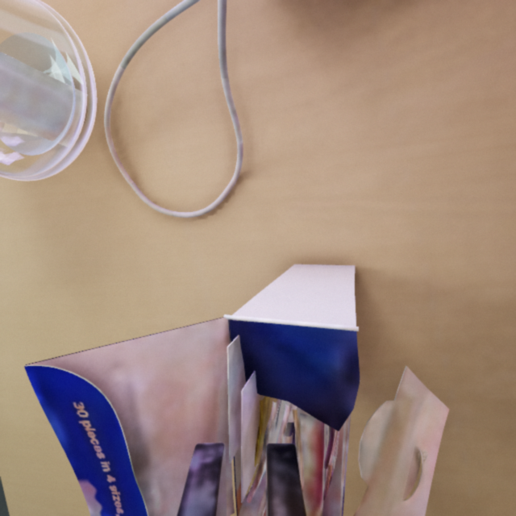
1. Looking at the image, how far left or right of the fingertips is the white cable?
3.0 cm left
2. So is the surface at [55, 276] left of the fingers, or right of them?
left
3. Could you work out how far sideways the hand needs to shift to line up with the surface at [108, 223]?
9.7 cm left
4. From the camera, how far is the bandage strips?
around 9.6 cm
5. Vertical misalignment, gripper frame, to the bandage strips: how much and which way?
1.2 cm up
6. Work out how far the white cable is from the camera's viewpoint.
around 14.7 cm
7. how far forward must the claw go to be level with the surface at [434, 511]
around 9.7 cm
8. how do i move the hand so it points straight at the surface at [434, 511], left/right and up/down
10.5 cm right, 10.5 cm down
